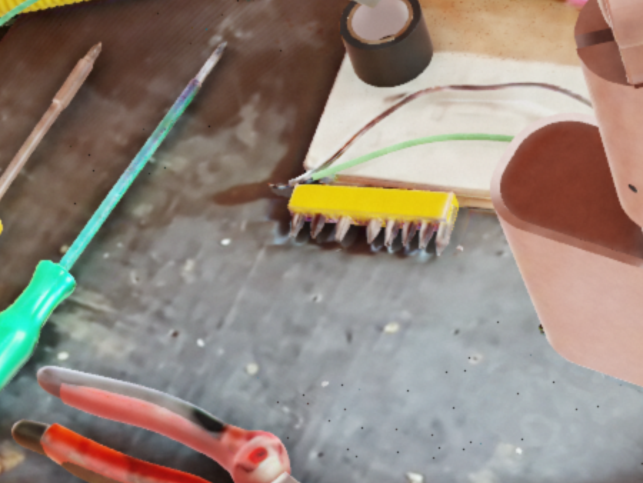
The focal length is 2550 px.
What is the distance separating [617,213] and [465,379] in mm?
246

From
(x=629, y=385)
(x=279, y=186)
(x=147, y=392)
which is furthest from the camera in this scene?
(x=279, y=186)

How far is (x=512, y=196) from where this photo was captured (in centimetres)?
90.5

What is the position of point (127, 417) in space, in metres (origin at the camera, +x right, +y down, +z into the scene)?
(-0.086, 0.078, 1.127)

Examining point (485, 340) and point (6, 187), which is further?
point (6, 187)

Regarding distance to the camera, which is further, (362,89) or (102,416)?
(362,89)

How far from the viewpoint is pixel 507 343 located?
1126 mm

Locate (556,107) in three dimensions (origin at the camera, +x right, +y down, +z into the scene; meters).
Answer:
(0.109, -0.062, 1.182)

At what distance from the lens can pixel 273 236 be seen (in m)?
1.193

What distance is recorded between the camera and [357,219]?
3.868ft

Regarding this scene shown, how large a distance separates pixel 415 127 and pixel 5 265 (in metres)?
0.209

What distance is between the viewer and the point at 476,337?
1.132 meters

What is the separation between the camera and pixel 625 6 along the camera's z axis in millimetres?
747

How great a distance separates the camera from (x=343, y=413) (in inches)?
44.40

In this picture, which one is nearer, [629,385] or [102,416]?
[629,385]

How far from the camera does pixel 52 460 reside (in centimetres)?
115.5

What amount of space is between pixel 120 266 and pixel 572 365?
9.06 inches

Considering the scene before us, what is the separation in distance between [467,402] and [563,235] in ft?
0.777

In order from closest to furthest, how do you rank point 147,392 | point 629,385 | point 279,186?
point 629,385
point 147,392
point 279,186

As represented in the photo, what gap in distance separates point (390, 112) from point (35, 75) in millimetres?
200

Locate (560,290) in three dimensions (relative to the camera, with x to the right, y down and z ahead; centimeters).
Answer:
(8.6, 1.8, 92.1)

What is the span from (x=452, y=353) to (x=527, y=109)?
0.130 metres

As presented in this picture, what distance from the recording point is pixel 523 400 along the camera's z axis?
1.107m
